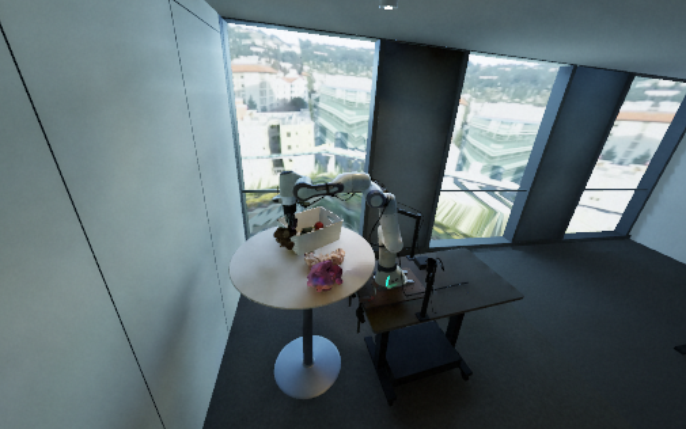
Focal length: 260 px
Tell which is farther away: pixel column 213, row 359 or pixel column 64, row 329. pixel column 213, row 359
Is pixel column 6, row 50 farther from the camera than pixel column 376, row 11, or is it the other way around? pixel column 376, row 11
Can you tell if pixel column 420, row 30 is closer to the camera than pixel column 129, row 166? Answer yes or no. no
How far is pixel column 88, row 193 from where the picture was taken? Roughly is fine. about 0.87 metres
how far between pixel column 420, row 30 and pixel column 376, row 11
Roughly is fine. about 0.58 metres
